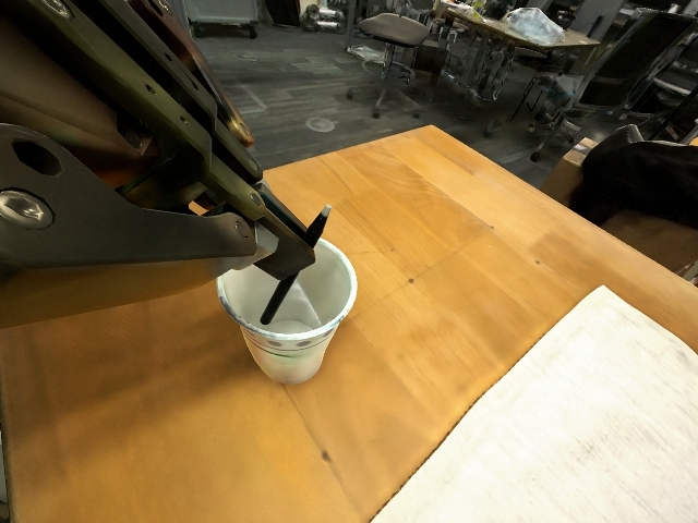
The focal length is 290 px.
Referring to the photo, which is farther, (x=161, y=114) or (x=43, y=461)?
(x=43, y=461)

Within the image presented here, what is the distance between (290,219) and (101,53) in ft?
0.251

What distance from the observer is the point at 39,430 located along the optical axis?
0.581 ft

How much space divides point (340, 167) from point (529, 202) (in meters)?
0.274

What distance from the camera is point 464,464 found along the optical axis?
195 millimetres

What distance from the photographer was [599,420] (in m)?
0.228

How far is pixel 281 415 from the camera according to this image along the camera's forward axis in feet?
0.660

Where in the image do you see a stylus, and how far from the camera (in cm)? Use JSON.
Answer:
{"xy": [285, 290], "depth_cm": 15.7}

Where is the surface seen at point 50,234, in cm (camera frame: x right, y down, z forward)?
(-4.1, -0.4, 4.0)

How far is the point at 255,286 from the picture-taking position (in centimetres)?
19.8

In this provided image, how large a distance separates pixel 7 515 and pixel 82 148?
2.958 ft

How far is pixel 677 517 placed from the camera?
0.194 meters

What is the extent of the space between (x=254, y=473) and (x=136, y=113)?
0.649 feet

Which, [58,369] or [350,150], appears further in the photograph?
[350,150]

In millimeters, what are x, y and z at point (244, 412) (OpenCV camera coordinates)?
(-71, 102, 199)

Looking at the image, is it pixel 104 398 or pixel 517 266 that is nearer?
pixel 104 398

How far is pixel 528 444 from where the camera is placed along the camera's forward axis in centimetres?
20.9

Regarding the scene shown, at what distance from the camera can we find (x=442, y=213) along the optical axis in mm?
374
